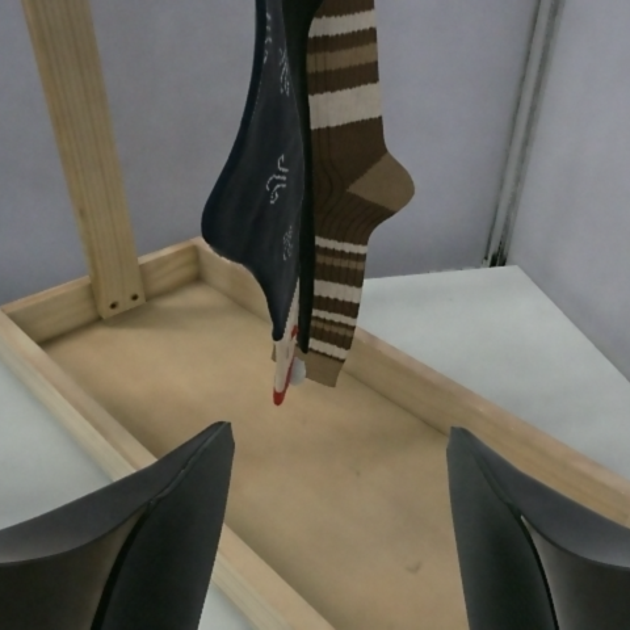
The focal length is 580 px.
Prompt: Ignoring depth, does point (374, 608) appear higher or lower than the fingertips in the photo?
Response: lower

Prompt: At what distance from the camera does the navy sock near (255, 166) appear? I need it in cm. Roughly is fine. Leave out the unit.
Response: 24

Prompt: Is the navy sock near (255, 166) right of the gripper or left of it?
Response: left

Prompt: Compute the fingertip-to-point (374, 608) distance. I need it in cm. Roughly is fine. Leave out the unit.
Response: 29

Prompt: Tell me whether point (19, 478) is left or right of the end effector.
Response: left

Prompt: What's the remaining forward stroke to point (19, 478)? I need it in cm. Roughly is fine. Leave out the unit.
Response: 15

